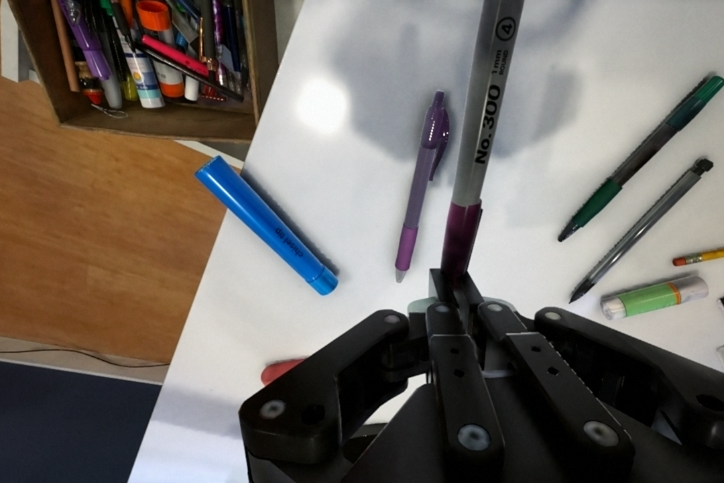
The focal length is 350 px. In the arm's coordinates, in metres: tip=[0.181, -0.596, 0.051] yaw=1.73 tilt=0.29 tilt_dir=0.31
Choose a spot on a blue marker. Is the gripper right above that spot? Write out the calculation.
Blue marker: pixel (291, 252)
Spot straight below the gripper: (422, 206)
Error right in the image ≈ -0.089 m
Error up in the image ≈ -0.025 m
Image right, in the arm's axes = (cos(yaw), sin(yaw)) = (cos(1.73), sin(1.73)) = (-0.159, 0.987)
Image up, in the arm's axes = (-sin(yaw), cos(yaw)) = (-0.987, -0.159)
Move = error right × image right + error up × image up = -0.089 × (-0.159, 0.987) + (-0.025) × (-0.987, -0.159) = (0.039, -0.084) m
Goal = tip + move = (0.181, -0.596) + (0.039, -0.084) = (0.220, -0.680) m
Length of the move = √(0.039² + (-0.084)²) = 0.093 m
Lined up (within 0.02 m)? 0.093 ≥ 0.02, so no
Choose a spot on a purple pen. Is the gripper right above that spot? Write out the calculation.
Purple pen: pixel (436, 127)
Spot straight below the gripper: (422, 206)
Error right in the image ≈ 0.005 m
Error up in the image ≈ 0.054 m
Image right, in the arm's axes = (cos(yaw), sin(yaw)) = (cos(1.73), sin(1.73)) = (-0.159, 0.987)
Image up, in the arm's axes = (-sin(yaw), cos(yaw)) = (-0.987, -0.159)
Move = error right × image right + error up × image up = 0.005 × (-0.159, 0.987) + 0.054 × (-0.987, -0.159) = (-0.054, -0.004) m
Goal = tip + move = (0.181, -0.596) + (-0.054, -0.004) = (0.127, -0.600) m
Length of the move = √((-0.054)² + (-0.004)²) = 0.054 m
Lined up (within 0.02 m)? 0.054 ≥ 0.02, so no
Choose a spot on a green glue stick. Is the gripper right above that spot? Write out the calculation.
Green glue stick: pixel (655, 301)
Spot straight below the gripper: (422, 206)
Error right in the image ≈ 0.202 m
Error up in the image ≈ -0.093 m
Image right, in the arm's axes = (cos(yaw), sin(yaw)) = (cos(1.73), sin(1.73)) = (-0.159, 0.987)
Image up, in the arm's axes = (-sin(yaw), cos(yaw)) = (-0.987, -0.159)
Move = error right × image right + error up × image up = 0.202 × (-0.159, 0.987) + (-0.093) × (-0.987, -0.159) = (0.060, 0.214) m
Goal = tip + move = (0.181, -0.596) + (0.060, 0.214) = (0.241, -0.382) m
Length of the move = √(0.060² + 0.214²) = 0.222 m
Lined up (within 0.02 m)? 0.222 ≥ 0.02, so no
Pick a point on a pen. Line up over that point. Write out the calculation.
Pen: pixel (704, 166)
Spot straight below the gripper: (422, 206)
Error right in the image ≈ 0.192 m
Error up in the image ≈ 0.024 m
Image right, in the arm's axes = (cos(yaw), sin(yaw)) = (cos(1.73), sin(1.73)) = (-0.159, 0.987)
Image up, in the arm's axes = (-sin(yaw), cos(yaw)) = (-0.987, -0.159)
Move = error right × image right + error up × image up = 0.192 × (-0.159, 0.987) + 0.024 × (-0.987, -0.159) = (-0.054, 0.186) m
Goal = tip + move = (0.181, -0.596) + (-0.054, 0.186) = (0.127, -0.410) m
Length of the move = √((-0.054)² + 0.186²) = 0.194 m
Lined up before moving (within 0.02 m)? 0.194 ≥ 0.02, so no
